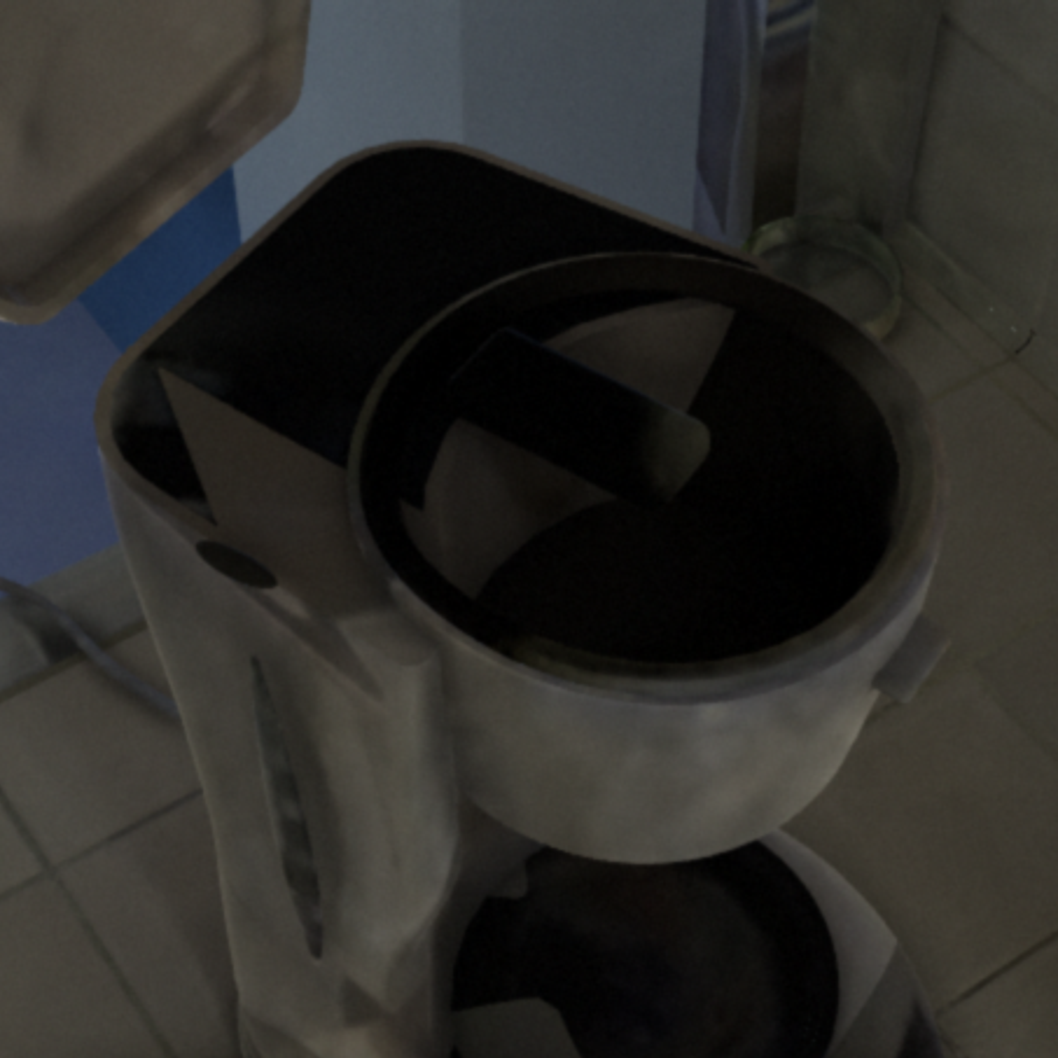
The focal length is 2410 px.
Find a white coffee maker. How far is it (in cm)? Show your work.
Location: (641, 613)
Edges: (152, 630), (950, 630)
Size in pixels = 950 - 152 = 798 px
True size ≈ 20.8 cm
Depth = focal length × true size / size in pixels = 2410 × 20.8 / 798 = 62.8 cm
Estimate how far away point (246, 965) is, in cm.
76.7
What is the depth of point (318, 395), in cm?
61.2
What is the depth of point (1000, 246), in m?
1.035
